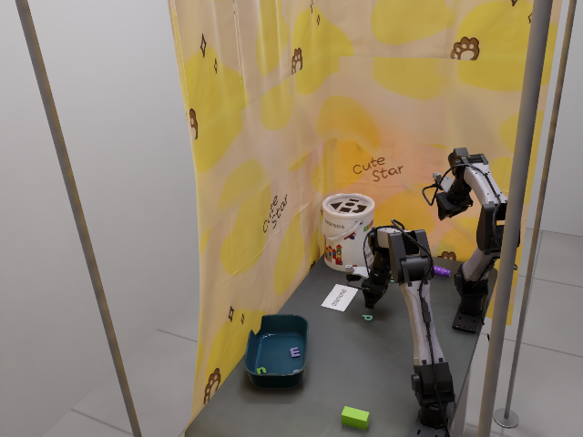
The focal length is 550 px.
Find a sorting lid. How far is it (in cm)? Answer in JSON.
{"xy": [330, 212], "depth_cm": 185.5}
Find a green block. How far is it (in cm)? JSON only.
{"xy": [352, 420], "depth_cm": 131.8}
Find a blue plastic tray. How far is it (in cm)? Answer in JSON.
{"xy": [269, 353], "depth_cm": 157.6}
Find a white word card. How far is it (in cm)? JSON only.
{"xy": [334, 300], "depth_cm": 178.6}
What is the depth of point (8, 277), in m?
2.05
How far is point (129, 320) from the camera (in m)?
2.70
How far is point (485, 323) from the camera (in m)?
2.78
